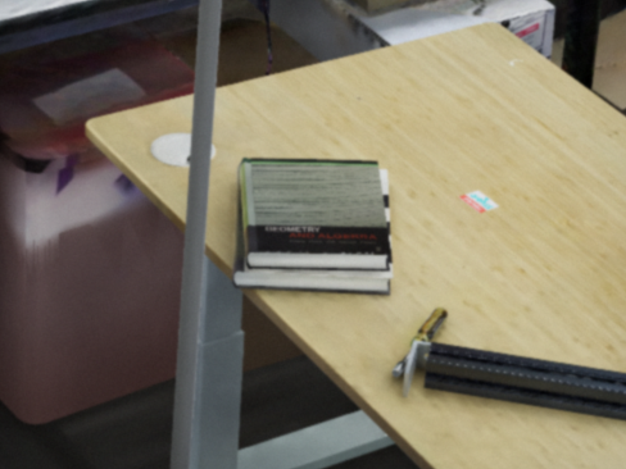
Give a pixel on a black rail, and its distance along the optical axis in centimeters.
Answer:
(525, 377), 318.7 centimeters

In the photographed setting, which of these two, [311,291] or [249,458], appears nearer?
[311,291]

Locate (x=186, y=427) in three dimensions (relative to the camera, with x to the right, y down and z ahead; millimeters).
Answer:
(-154, 235, 3027)

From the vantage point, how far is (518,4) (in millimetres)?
4313

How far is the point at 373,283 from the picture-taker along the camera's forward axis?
3398 mm

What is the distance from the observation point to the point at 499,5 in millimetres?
4307

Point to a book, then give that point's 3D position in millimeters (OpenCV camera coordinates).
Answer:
(339, 281), at (36, 64, 3395)

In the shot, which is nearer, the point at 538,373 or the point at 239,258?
the point at 538,373

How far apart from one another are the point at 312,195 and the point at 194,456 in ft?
2.505

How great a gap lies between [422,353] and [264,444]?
105.1 centimetres

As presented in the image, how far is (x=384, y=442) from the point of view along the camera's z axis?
14.123 ft

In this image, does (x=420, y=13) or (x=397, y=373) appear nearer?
(x=397, y=373)

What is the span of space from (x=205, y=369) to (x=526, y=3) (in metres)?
0.885

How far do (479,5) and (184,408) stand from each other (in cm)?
149.8

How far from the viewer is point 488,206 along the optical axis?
11.850ft

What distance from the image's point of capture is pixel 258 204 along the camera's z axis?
3468 millimetres

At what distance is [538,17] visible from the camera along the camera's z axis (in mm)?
4307

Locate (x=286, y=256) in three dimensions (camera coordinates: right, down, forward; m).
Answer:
(-0.036, 0.031, 3.381)

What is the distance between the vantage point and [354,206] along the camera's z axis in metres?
3.477
